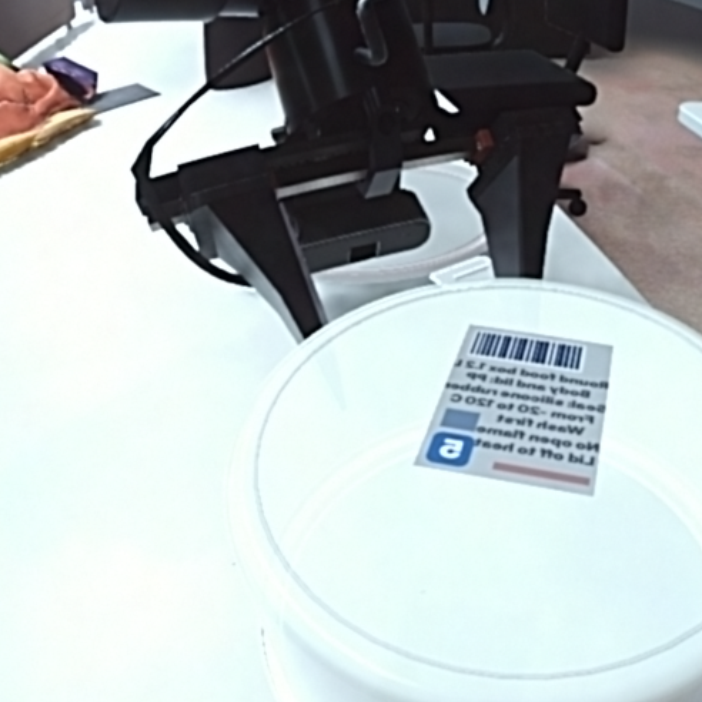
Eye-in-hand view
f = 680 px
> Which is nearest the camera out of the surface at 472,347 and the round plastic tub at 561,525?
round plastic tub at 561,525
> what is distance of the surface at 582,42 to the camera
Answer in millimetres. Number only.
1646
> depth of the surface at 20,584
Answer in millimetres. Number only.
232
